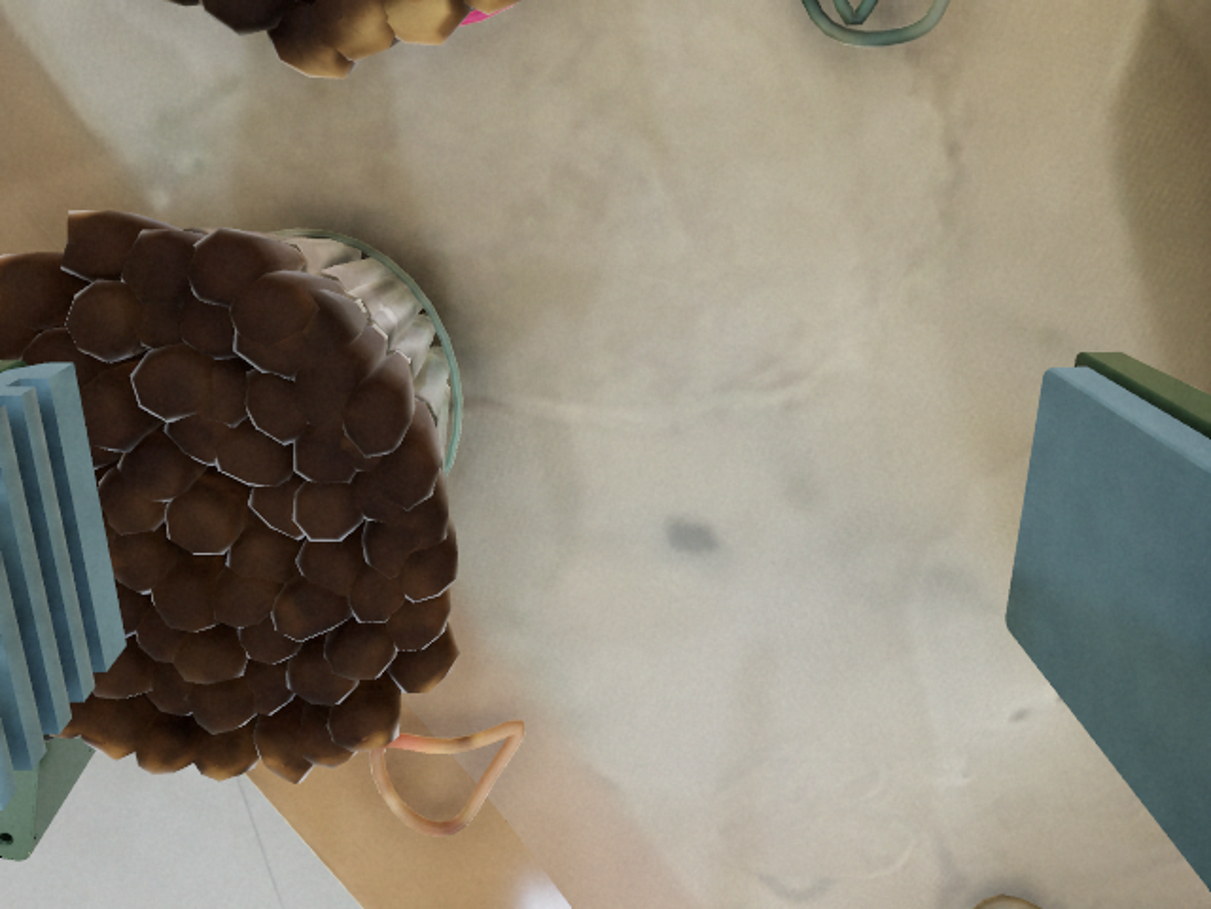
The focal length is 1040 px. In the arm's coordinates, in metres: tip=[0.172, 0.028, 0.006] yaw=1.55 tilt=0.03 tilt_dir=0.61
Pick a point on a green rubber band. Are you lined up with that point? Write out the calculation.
Green rubber band: at (871, 38)
Where the gripper would land: (553, 267)
Gap right in the picture ~ 0.045 m
Gap up in the picture ~ 0.034 m
Picture right, in the arm's axes = (cos(yaw), sin(yaw)) = (cos(1.55), sin(1.55)) = (0.021, 1.000)
Picture up, in the arm's axes = (-sin(yaw), cos(yaw)) = (-1.000, 0.021)
Move = gap right * picture right + gap up * picture up = 0.045 * (0.021, 1.000) + 0.034 * (-1.000, 0.021) = (-0.033, 0.046) m
Target = tip + move = (0.172, 0.028) + (-0.033, 0.046) = (0.139, 0.074) m
Distance to move = sqrt((-0.033)**2 + 0.046**2) = 0.057 m
Lined up (within 0.02 m)? 0.057 >= 0.02, so no
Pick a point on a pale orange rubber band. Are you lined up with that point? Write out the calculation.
Pale orange rubber band: at (379, 773)
Where the gripper would land: (553, 267)
Gap right in the picture ~ -0.034 m
Gap up in the picture ~ -0.094 m
Picture right, in the arm's axes = (cos(yaw), sin(yaw)) = (cos(1.55), sin(1.55)) = (0.021, 1.000)
Picture up, in the arm's axes = (-sin(yaw), cos(yaw)) = (-1.000, 0.021)
Move = gap right * picture right + gap up * picture up = -0.034 * (0.021, 1.000) + (-0.094) * (-1.000, 0.021) = (0.093, -0.036) m
Target = tip + move = (0.172, 0.028) + (0.093, -0.036) = (0.265, -0.008) m
Distance to move = sqrt(0.093**2 + (-0.036)**2) = 0.100 m
Lined up (within 0.02 m)? 0.100 >= 0.02, so no
